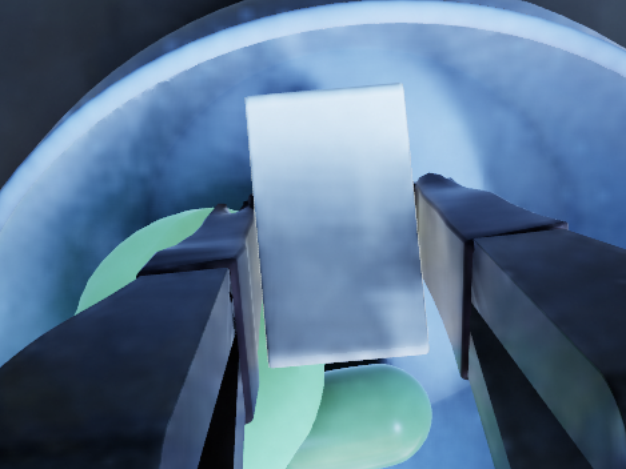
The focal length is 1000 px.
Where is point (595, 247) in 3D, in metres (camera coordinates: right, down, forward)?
(0.031, 0.001, 0.110)

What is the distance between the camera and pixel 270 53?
0.541ft

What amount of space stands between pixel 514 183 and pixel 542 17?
6.6cm

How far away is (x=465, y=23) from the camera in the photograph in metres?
0.11

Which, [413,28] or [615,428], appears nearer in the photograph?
[615,428]

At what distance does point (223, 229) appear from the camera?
0.448 ft

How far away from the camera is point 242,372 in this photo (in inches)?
5.10

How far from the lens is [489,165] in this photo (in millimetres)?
177

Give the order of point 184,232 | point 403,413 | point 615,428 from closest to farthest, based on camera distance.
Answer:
point 615,428 < point 184,232 < point 403,413

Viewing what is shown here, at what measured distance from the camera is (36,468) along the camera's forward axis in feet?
0.25

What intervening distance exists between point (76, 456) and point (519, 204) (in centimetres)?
12.0

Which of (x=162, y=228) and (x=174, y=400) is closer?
(x=174, y=400)

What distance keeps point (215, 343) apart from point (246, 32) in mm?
35

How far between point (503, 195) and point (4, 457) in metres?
0.12

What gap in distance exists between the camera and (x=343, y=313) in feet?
0.43

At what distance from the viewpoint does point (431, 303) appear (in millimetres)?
190

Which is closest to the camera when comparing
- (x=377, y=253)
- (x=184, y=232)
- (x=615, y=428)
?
(x=615, y=428)

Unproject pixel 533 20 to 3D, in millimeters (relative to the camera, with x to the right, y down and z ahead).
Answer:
(25, -24, 113)

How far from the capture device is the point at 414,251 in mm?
132

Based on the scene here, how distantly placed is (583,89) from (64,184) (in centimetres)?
8.2

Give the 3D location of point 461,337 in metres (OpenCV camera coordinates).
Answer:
(0.019, 0.013, 0.129)

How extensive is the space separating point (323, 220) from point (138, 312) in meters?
0.03
